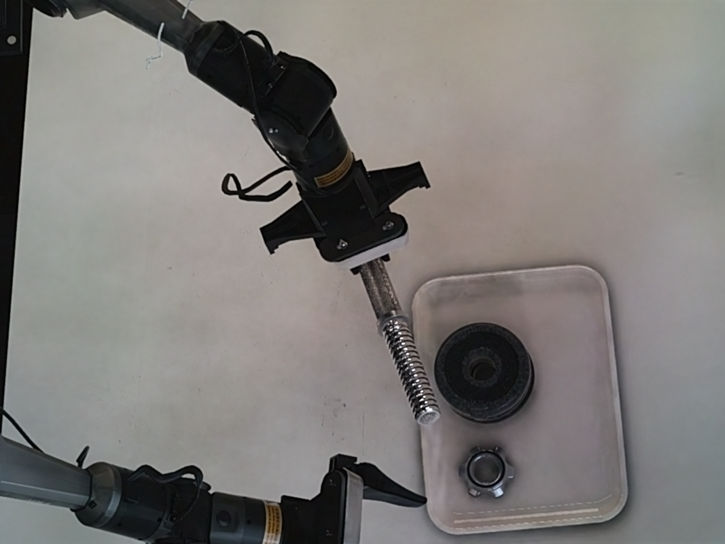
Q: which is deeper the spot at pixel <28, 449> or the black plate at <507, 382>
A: black plate at <507, 382>
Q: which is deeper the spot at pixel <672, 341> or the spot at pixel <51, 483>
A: spot at pixel <672, 341>
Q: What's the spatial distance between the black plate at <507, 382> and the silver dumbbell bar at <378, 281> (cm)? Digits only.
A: 17
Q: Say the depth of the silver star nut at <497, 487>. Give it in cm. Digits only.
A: 241
